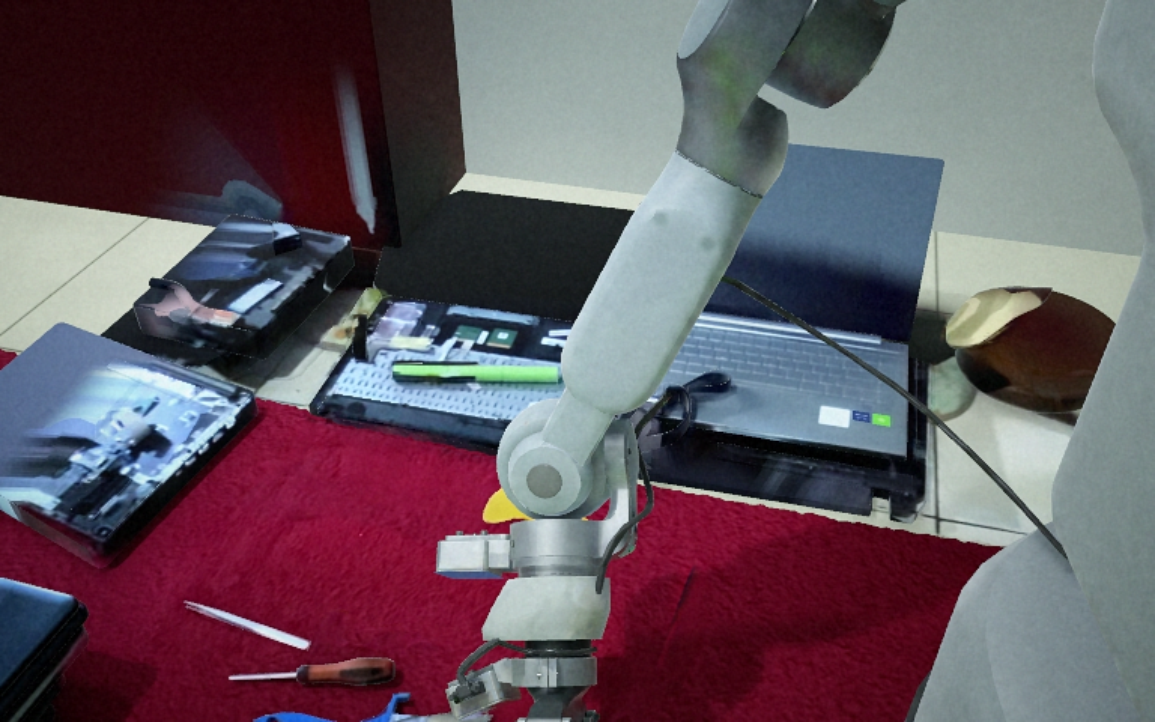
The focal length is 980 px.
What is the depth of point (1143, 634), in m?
0.32
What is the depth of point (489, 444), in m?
1.06
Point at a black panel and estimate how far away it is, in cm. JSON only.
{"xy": [510, 239], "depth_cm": 142.7}
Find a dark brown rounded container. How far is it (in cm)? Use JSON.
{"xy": [1057, 339], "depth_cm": 113.5}
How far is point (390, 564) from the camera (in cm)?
94.8
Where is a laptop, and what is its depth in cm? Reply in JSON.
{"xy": [32, 692], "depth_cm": 75.6}
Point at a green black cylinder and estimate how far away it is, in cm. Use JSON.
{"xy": [420, 370], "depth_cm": 114.7}
